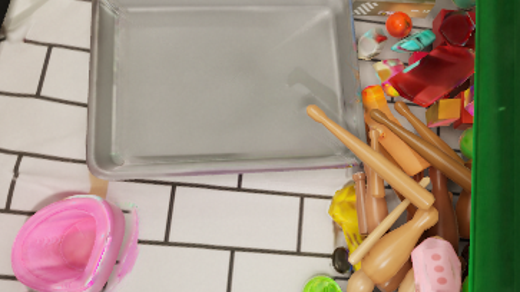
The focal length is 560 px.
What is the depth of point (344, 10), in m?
0.746
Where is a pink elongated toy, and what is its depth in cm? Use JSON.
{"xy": [443, 269], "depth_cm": 62.1}
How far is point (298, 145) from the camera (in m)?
0.706
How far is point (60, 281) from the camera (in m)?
0.582
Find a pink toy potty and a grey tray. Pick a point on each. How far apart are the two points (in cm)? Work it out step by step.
Pink toy potty: at (78, 229), depth ~ 62.9 cm
Grey tray: at (219, 76), depth ~ 71.6 cm
Gap across the image ~ 22.6 cm
Depth gap = 71.6 - 62.9 = 8.7 cm
Straight-line distance = sqrt(gap across the image**2 + depth gap**2) = sqrt(22.6**2 + 8.7**2) = 24.2 cm
